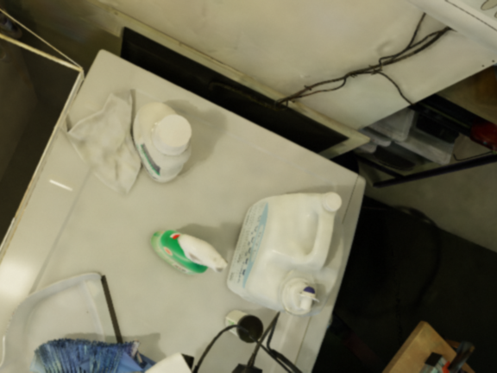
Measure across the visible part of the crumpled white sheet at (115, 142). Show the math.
Physical span ≈ 15.3 cm
Endpoints: (97, 112), (136, 178)
Span in the image = √((136 - 97)² + (178 - 112)²) = 77 px
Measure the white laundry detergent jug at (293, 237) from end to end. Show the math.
Physical span ≈ 21.9 cm
Endpoints: (272, 309), (307, 193)
Span in the image = √((307 - 272)² + (309 - 193)²) = 121 px
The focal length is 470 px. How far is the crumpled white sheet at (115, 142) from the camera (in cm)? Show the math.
Distance = focal length × physical span / span in the image = 470 × 15.3 / 77 = 93.4 cm
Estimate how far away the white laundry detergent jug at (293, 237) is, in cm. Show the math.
Distance = focal length × physical span / span in the image = 470 × 21.9 / 121 = 85.1 cm
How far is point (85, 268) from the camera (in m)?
0.939
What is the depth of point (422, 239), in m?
2.339
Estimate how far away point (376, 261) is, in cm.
225.6
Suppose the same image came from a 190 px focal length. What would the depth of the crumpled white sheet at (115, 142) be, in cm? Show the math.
Distance = focal length × physical span / span in the image = 190 × 15.3 / 77 = 37.8 cm
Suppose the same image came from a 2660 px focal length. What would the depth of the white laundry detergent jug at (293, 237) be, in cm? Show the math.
Distance = focal length × physical span / span in the image = 2660 × 21.9 / 121 = 481.4 cm
